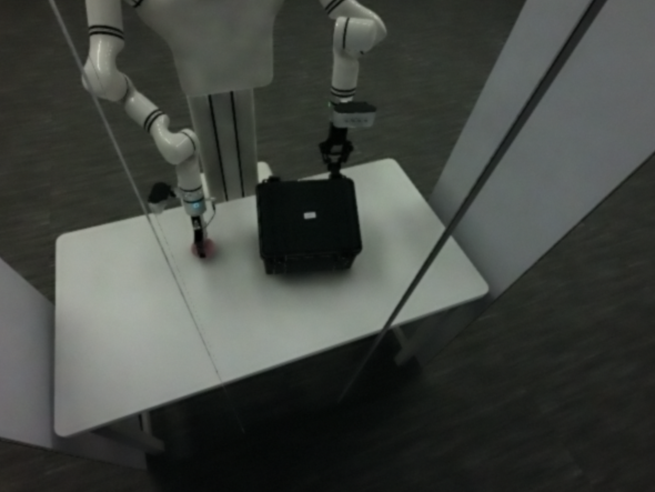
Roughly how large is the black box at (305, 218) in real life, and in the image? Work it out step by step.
Real size: about 27.3 cm
Opposite edges: (257, 224), (358, 213)
Size in pixels = sqrt((358 - 257)^2 + (224 - 213)^2) = 102 px
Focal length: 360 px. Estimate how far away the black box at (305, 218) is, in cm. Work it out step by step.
Distance = focal length * real size / size in pixels = 360 * 27.3 / 102 = 96.4 cm
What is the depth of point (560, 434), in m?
1.503
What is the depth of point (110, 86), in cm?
77.7
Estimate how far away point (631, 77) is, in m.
0.622
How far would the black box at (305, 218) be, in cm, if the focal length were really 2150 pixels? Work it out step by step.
Distance = focal length * real size / size in pixels = 2150 * 27.3 / 102 = 575.4 cm
